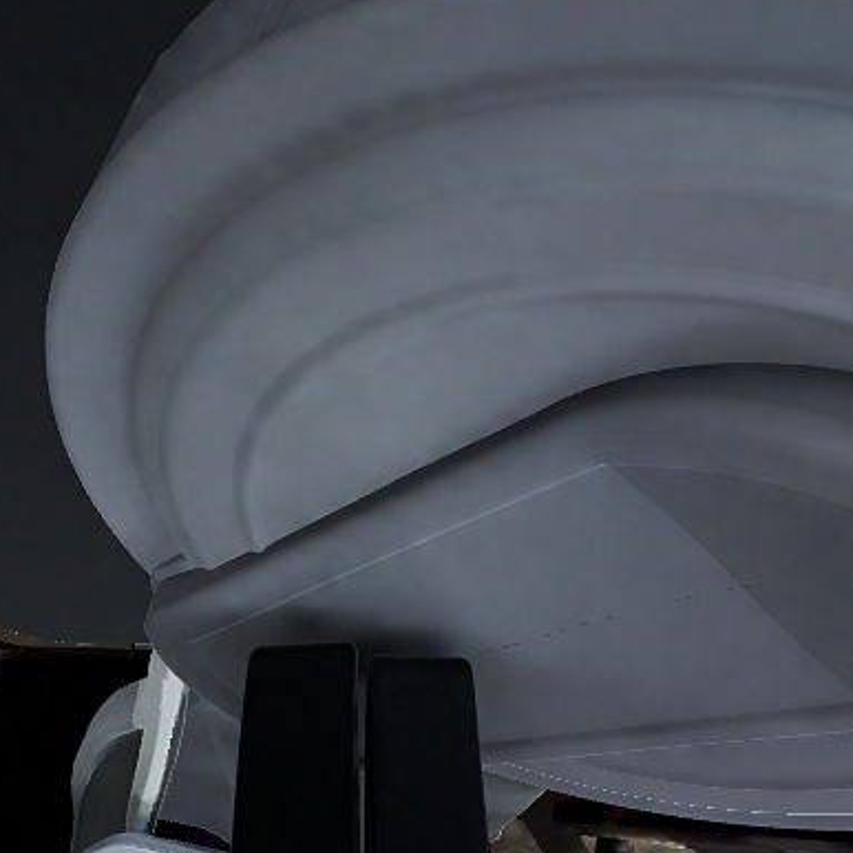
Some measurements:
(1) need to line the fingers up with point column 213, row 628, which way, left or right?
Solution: left
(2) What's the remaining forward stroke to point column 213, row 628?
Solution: around 7 mm
